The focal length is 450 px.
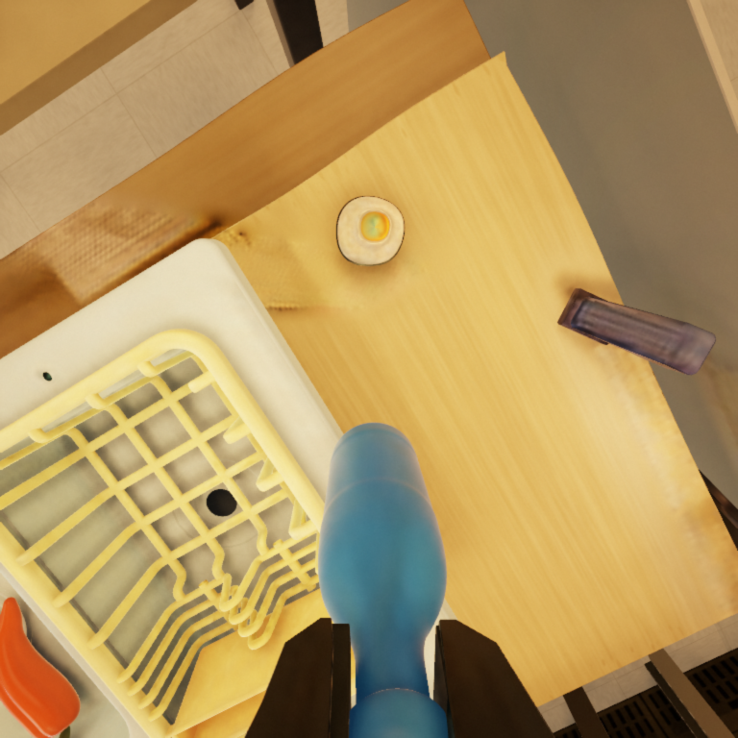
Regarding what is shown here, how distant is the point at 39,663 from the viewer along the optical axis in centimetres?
26.5

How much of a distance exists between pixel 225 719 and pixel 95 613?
82mm

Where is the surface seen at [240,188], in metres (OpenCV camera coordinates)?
(-0.074, -0.104, 0.260)

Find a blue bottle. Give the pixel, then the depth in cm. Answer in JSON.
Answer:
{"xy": [365, 505], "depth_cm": 10.7}

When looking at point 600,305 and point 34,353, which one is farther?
point 600,305

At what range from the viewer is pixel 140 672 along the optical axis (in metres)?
0.221

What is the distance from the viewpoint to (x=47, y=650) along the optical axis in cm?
27.8

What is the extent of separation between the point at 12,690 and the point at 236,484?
0.573ft

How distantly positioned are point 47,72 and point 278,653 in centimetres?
33.8

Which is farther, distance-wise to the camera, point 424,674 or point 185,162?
point 185,162

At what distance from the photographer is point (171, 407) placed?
9.19 inches

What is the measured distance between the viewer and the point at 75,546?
0.734 ft

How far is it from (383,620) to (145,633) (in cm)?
21.2

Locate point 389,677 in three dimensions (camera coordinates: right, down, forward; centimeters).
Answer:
(0.3, 5.0, 7.2)

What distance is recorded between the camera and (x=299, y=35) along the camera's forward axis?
424 millimetres

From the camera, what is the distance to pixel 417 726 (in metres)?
0.063

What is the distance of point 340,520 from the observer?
107 mm

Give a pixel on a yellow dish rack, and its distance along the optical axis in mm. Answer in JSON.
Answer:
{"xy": [219, 684], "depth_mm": 222}

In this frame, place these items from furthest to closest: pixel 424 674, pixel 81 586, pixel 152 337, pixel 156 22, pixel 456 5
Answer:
pixel 156 22
pixel 456 5
pixel 81 586
pixel 152 337
pixel 424 674
